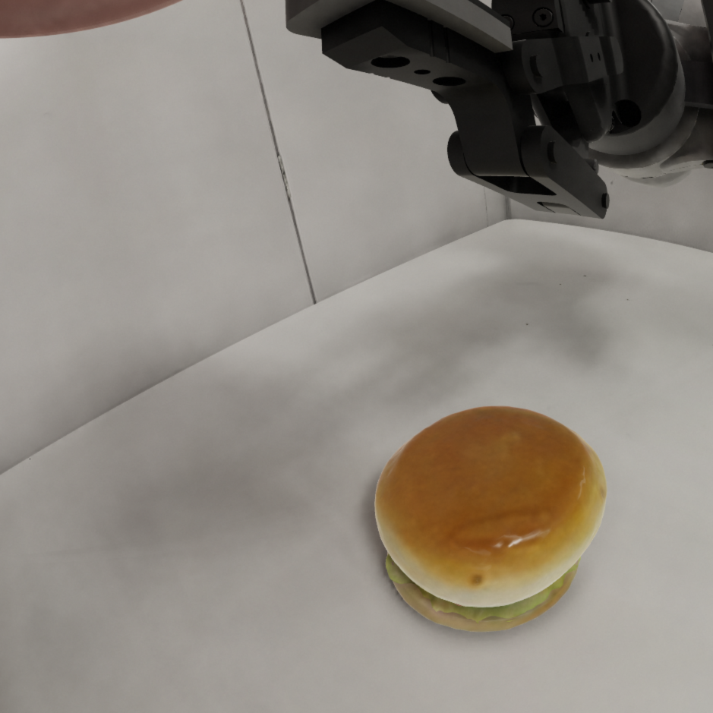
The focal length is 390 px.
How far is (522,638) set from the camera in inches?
4.52

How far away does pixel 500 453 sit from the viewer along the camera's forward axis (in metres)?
0.122

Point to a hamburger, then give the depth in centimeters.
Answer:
[493,548], 9.8 centimeters

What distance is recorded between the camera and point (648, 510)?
0.477 ft

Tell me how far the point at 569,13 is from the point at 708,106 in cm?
9.7

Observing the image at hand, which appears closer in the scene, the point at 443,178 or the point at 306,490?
the point at 306,490

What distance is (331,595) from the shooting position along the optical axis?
5.87 inches

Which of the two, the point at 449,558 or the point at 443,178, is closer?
the point at 449,558

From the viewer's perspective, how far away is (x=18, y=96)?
18.5 centimetres

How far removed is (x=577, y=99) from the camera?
84 mm

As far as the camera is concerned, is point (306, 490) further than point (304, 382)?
No

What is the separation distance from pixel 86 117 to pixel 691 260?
71.3 cm

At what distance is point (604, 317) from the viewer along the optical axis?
0.310 meters

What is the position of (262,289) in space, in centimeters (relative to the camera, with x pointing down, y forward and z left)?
(-7.1, 40.1, 9.9)

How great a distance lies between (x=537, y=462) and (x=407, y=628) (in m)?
0.085

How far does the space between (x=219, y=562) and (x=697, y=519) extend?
0.242 meters

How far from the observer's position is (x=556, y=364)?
0.869 ft

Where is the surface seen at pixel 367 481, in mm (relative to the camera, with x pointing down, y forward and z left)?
(68, 206, -6)
